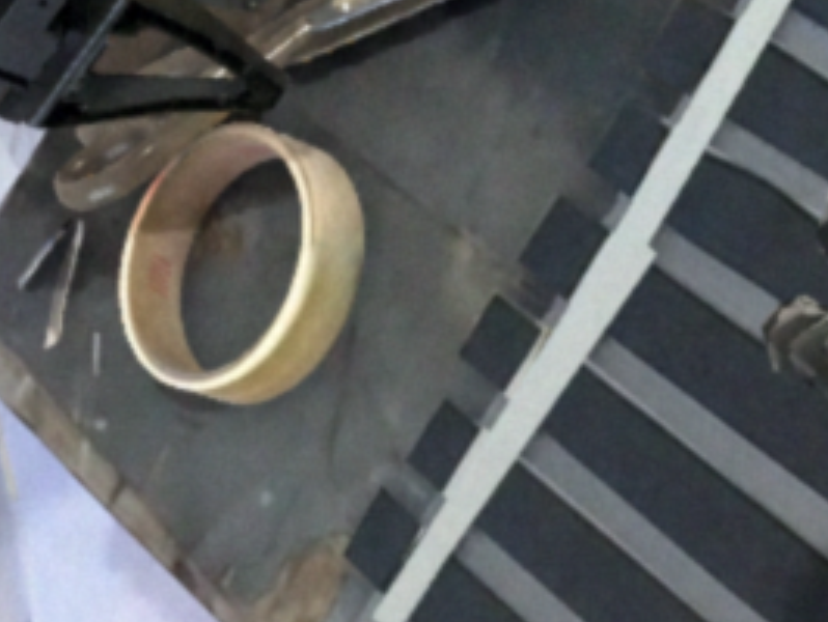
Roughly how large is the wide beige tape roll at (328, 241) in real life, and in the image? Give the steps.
True size ≈ 8.9 cm
Edges: (199, 393), (285, 134)
Size in the image = √((285 − 199)² + (393 − 134)²) = 273 px
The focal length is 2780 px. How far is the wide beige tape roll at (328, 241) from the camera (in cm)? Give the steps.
Depth = focal length × true size / size in the image = 2780 × 8.9 / 273 = 90.6 cm
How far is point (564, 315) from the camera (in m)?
0.83
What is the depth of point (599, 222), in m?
0.83
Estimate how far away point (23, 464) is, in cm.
164.0
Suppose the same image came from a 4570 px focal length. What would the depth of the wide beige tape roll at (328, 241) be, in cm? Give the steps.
Depth = focal length × true size / size in the image = 4570 × 8.9 / 273 = 149.0 cm
